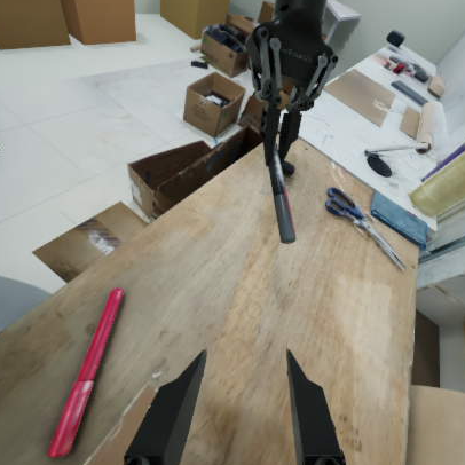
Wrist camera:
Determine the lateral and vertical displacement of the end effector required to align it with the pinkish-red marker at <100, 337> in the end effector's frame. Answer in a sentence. You'd move 15.9 centimeters left and 6.0 centimeters down.
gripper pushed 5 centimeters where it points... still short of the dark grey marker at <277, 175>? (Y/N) Y
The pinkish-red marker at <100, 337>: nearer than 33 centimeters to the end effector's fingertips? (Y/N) Y
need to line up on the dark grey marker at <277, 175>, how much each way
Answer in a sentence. Translate 2.6 centimeters right and 10.8 centimeters up.
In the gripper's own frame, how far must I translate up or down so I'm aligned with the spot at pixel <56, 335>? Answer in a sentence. It's 5.8 centimeters down.
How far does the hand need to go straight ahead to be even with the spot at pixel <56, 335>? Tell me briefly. About 10.0 centimeters, forward only.
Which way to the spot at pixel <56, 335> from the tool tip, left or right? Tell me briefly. Should be left.
